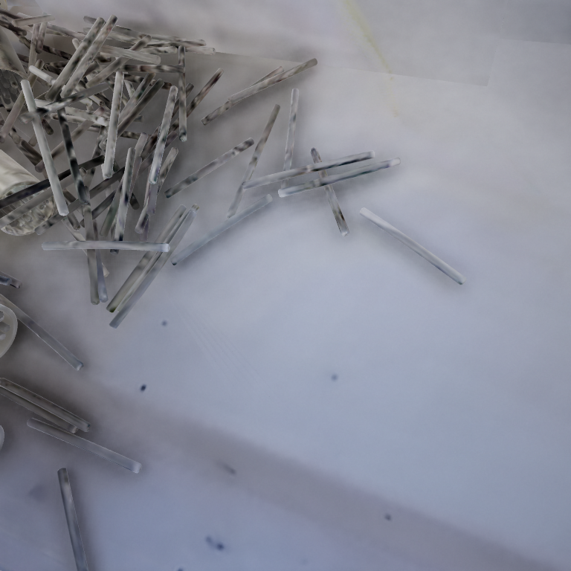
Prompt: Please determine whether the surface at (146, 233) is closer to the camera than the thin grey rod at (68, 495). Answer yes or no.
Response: no

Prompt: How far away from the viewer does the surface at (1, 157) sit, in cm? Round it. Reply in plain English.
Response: The distance from the camera to the surface at (1, 157) is 16 cm.

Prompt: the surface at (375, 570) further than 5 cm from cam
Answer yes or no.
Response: yes

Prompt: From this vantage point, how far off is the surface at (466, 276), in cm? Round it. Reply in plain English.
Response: The camera sees the surface at (466, 276) at a depth of 13 cm.

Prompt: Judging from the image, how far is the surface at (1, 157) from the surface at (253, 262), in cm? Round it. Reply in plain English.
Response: The estimated distance from the surface at (253, 262) to the surface at (1, 157) is 10 cm.

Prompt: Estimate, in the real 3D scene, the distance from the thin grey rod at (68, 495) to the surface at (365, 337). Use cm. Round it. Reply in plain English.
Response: Taking depth into account, the thin grey rod at (68, 495) and the surface at (365, 337) are 9 cm apart.

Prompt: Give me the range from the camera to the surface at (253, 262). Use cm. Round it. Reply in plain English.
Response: The surface at (253, 262) sits 14 cm from the camera.

